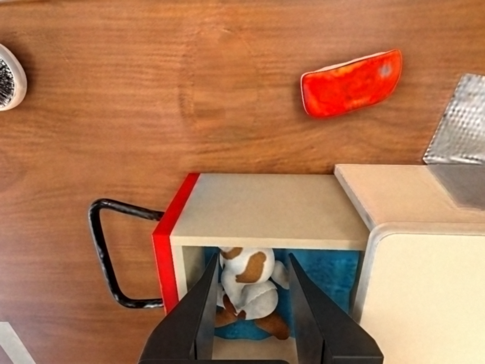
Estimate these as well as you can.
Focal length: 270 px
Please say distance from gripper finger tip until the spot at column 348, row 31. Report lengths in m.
0.162 m
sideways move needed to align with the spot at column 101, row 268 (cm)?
left by 14.7 cm
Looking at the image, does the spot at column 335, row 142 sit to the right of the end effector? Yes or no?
yes
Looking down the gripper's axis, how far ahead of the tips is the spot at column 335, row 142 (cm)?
4.4 cm
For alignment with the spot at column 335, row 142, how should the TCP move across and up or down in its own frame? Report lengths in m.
right by 0.063 m and up by 0.073 m
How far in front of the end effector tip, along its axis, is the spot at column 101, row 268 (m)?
0.073 m
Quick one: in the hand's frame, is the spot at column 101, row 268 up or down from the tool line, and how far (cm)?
down by 5.5 cm
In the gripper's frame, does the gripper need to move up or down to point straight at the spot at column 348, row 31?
up
